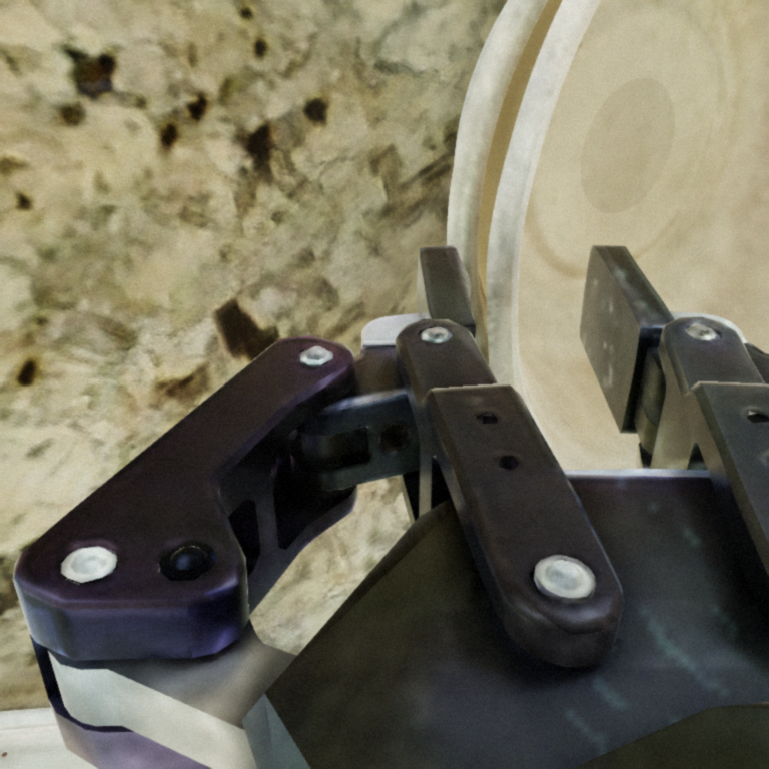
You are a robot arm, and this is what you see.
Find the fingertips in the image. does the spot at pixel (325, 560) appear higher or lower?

lower

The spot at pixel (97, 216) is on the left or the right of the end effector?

left

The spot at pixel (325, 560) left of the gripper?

yes

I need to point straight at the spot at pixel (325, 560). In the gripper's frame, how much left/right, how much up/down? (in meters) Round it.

left: 0.05 m / down: 0.15 m

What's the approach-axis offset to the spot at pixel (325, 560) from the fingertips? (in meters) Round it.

0.08 m

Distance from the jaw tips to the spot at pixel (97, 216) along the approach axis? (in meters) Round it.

0.04 m

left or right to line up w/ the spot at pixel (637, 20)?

right

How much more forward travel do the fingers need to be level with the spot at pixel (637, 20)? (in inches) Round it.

4 in

